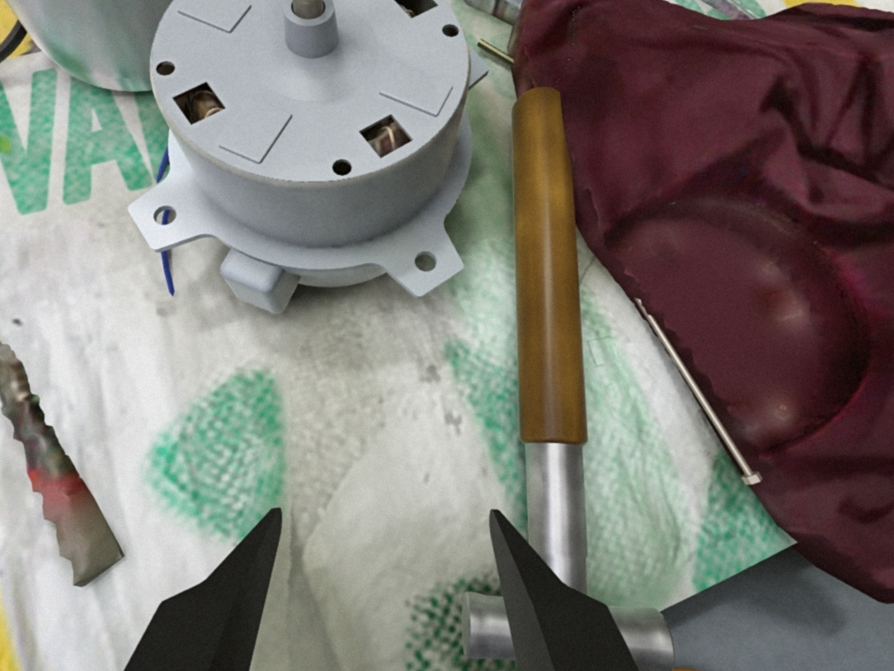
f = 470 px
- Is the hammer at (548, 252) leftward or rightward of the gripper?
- right
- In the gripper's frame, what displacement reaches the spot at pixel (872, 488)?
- right: 19.5 centimetres, down: 3.9 centimetres and forward: 6.4 centimetres
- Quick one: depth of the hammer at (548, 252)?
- 19.4 centimetres
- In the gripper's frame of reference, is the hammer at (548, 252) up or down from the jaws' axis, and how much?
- up: 5.1 centimetres
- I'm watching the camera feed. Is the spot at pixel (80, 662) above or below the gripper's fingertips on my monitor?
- below
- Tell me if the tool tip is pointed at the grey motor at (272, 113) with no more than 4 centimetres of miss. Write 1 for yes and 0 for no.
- 0
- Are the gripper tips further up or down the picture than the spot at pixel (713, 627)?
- up
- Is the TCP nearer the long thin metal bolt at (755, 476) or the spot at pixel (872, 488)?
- the long thin metal bolt at (755, 476)
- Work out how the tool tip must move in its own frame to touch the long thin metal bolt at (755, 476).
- right: 15.0 centimetres, down: 3.6 centimetres and forward: 6.8 centimetres
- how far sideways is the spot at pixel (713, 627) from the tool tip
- right: 18.3 centimetres
